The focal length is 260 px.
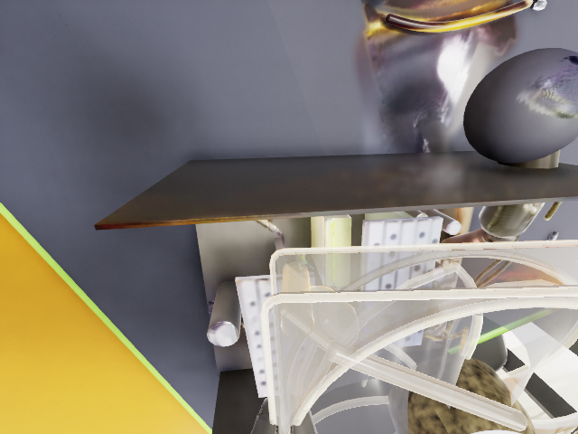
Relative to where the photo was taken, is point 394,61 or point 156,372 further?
point 156,372

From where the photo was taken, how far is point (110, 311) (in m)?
0.168

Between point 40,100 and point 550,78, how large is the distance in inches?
8.15

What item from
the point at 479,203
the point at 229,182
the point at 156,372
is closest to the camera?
the point at 479,203

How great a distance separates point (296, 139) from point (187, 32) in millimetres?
71

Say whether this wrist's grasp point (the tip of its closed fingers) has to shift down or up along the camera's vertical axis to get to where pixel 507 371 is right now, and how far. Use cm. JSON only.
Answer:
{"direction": "down", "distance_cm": 35.3}

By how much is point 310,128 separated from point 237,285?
0.296 feet

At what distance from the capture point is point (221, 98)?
133mm

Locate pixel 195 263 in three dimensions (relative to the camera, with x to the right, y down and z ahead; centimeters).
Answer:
(-5.9, 2.9, 16.3)

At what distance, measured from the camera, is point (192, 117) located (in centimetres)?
13.4

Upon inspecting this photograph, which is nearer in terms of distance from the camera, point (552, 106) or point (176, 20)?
point (552, 106)

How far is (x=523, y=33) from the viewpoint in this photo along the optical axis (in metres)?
0.138

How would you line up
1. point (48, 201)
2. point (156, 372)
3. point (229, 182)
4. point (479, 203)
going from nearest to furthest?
point (479, 203) → point (229, 182) → point (48, 201) → point (156, 372)

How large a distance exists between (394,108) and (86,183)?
0.172 meters

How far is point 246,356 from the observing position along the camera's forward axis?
0.594 ft

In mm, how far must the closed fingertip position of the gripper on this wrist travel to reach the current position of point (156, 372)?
151

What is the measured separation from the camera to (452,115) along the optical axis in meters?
0.149

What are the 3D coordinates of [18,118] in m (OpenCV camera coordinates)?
(-0.131, -0.047, 0.126)

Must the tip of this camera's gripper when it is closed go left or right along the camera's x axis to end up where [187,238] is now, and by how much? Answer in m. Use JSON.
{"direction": "left", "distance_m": 0.060}

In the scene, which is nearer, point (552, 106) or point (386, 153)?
point (552, 106)

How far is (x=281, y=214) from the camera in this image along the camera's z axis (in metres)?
0.060

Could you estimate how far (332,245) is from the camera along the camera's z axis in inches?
4.83

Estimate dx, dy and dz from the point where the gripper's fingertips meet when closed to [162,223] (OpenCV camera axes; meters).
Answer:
(-0.027, -0.061, -0.027)

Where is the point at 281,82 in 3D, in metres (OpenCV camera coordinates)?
(-0.004, -0.069, 0.133)

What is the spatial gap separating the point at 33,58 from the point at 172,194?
11.3 centimetres

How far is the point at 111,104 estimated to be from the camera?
12.8 centimetres

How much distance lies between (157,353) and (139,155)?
0.137m
